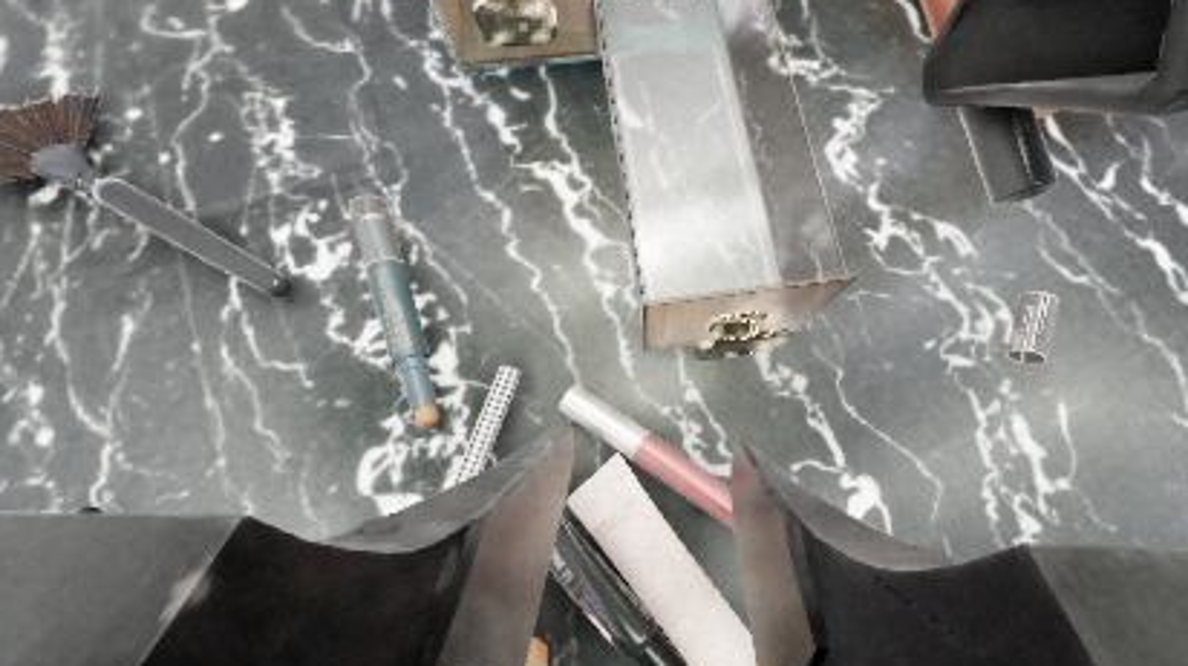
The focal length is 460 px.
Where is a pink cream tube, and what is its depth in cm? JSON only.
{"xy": [707, 641], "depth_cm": 17.6}
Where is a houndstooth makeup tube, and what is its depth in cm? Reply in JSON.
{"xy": [503, 390], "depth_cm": 21.2}
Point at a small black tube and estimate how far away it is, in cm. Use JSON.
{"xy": [612, 624], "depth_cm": 18.2}
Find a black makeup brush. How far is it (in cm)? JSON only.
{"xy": [15, 134], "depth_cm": 23.7}
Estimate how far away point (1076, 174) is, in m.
0.269
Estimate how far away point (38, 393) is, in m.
0.214
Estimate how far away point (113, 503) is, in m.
0.202
